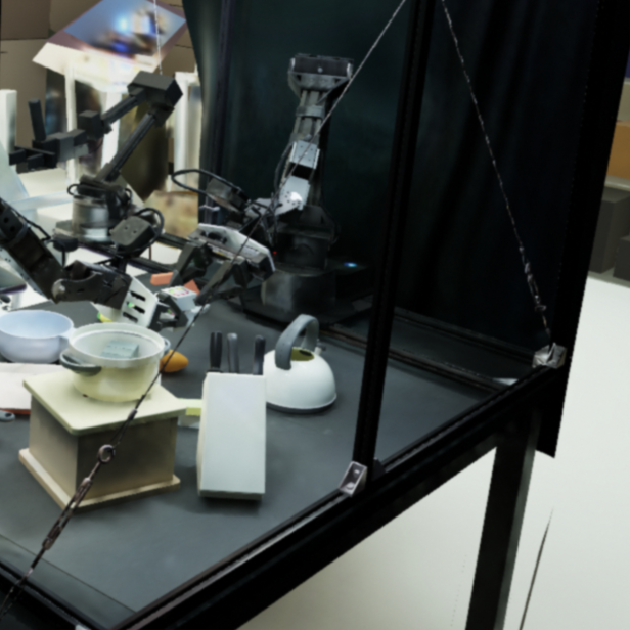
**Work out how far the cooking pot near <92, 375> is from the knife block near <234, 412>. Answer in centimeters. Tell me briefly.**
About 18 centimetres.

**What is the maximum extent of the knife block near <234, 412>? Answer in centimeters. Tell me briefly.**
Looks like 15 centimetres.

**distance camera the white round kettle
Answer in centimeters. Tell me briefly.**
151 centimetres from the camera.

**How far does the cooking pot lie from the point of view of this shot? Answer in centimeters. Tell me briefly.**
Roughly 124 centimetres from the viewpoint.

